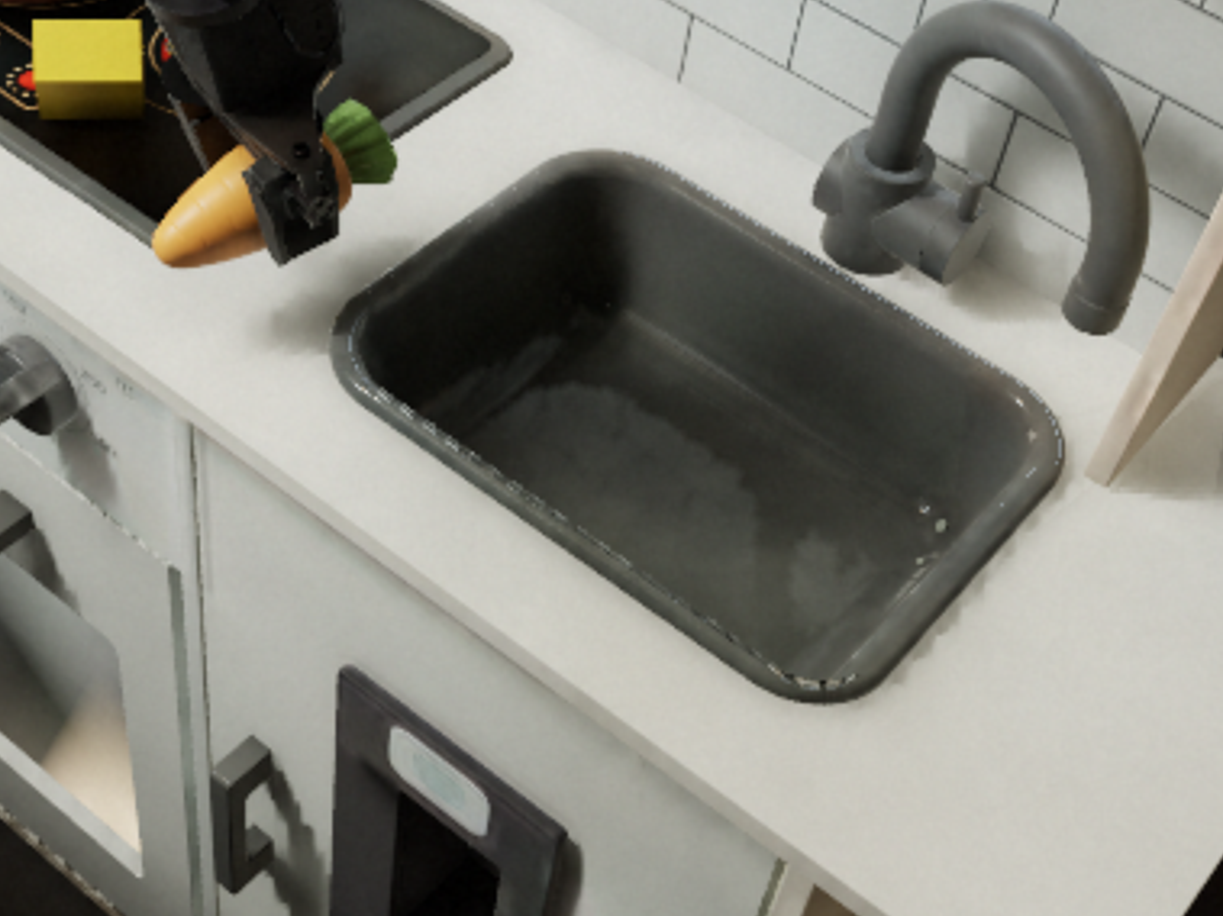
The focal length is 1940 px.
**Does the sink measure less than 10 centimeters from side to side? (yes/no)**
no

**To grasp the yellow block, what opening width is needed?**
roughly 4.1 centimeters

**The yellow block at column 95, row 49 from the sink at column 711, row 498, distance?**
roughly 29.4 centimeters

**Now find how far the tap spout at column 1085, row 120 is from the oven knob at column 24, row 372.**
roughly 40.1 centimeters

